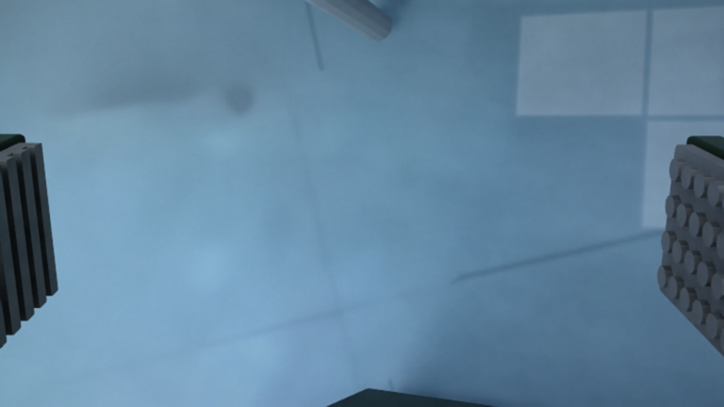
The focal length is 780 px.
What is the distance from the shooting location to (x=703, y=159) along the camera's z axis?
0.098 meters

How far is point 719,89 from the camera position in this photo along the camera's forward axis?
0.847m

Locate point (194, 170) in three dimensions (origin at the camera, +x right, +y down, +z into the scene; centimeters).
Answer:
(-24.3, -4.9, 112.4)

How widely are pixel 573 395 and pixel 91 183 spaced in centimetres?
77.3

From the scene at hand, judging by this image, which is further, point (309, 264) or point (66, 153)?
point (66, 153)

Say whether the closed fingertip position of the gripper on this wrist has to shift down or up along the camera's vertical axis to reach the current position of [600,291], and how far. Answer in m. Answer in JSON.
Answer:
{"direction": "down", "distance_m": 0.103}

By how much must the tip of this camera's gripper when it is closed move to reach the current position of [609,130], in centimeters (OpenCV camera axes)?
(28.6, -8.2, 76.9)

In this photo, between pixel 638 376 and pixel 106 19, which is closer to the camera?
pixel 638 376

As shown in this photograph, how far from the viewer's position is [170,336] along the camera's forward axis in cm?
112.9

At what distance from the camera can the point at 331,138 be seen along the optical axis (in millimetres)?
1037

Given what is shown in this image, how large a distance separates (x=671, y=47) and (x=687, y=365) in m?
0.353

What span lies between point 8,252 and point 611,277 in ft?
2.814

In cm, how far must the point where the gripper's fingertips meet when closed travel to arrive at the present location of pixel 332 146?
91.6

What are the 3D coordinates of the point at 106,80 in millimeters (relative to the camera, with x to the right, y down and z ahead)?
(-396, -190, 1198)

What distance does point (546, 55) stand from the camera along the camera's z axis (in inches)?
36.43

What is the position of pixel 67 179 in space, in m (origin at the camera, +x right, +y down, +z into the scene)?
(-0.464, -0.038, 1.222)

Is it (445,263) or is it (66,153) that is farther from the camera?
(66,153)

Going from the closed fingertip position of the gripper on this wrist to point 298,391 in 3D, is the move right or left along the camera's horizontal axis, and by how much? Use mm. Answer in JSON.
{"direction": "left", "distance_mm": 85}

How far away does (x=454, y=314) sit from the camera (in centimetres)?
95.8

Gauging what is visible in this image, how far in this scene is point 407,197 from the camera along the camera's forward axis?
0.989 metres

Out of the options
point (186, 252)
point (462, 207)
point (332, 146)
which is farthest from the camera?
point (186, 252)

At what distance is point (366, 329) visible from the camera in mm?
1005

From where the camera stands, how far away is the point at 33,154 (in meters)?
0.104

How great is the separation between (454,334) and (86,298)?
23.27 inches

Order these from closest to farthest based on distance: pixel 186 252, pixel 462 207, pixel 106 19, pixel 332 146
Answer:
pixel 462 207 → pixel 332 146 → pixel 186 252 → pixel 106 19

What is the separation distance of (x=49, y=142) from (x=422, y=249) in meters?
0.652

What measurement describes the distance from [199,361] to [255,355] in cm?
9.5
